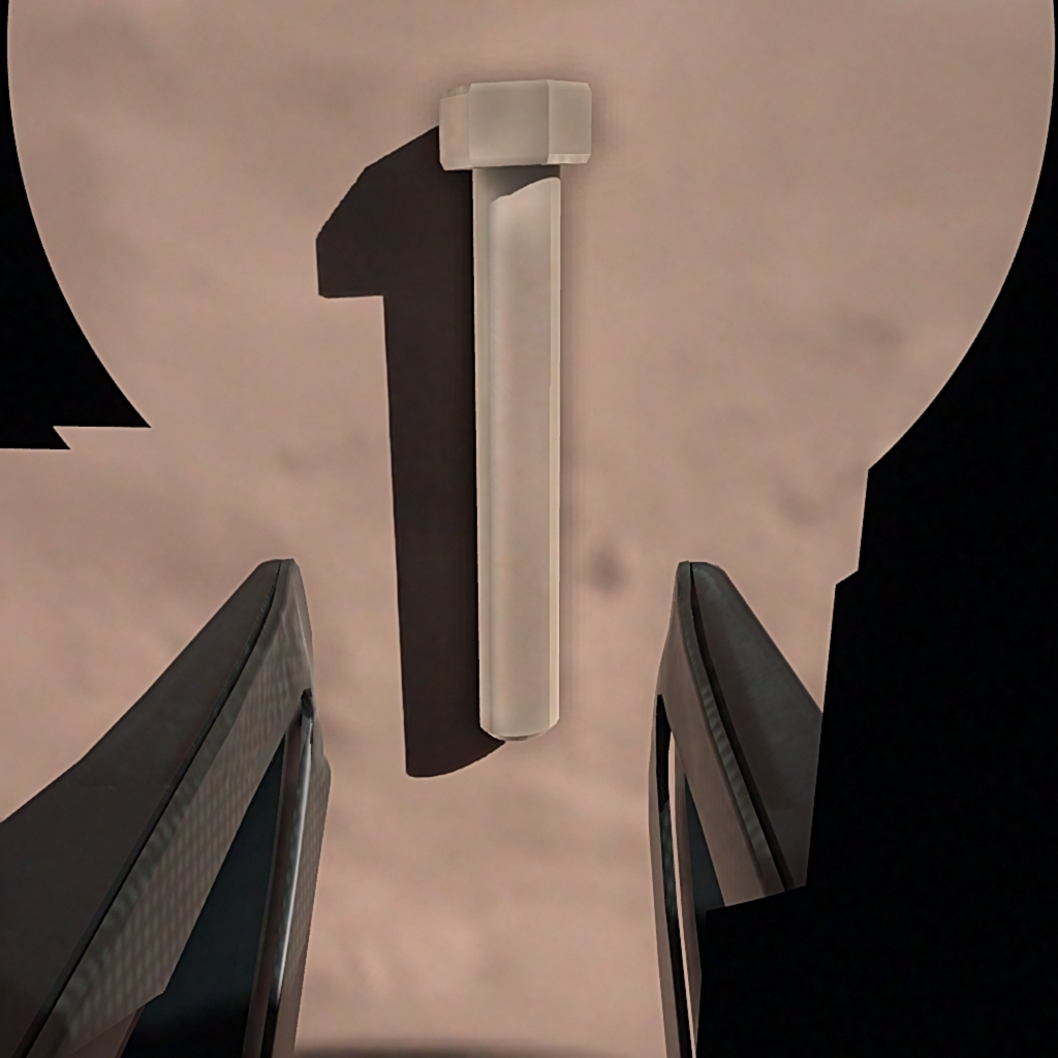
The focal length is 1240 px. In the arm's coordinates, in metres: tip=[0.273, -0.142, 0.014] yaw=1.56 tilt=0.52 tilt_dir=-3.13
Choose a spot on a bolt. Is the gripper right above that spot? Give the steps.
Bolt: at (508, 228)
Spot straight below the gripper: (495, 531)
Error right in the picture ~ 0.002 m
Error up in the picture ~ 0.036 m
Picture right, in the arm's axes = (cos(yaw), sin(yaw)) = (cos(1.56), sin(1.56)) = (0.011, 1.000)
Picture up, in the arm's axes = (-sin(yaw), cos(yaw)) = (-1.000, 0.011)
Move = error right * picture right + error up * picture up = 0.002 * (0.011, 1.000) + 0.036 * (-1.000, 0.011) = (-0.036, 0.002) m
Target = tip + move = (0.273, -0.142) + (-0.036, 0.002) = (0.237, -0.140) m
Length of the move = sqrt((-0.036)**2 + 0.002**2) = 0.036 m
Lined up (within 0.02 m)? 0.036 >= 0.02, so no
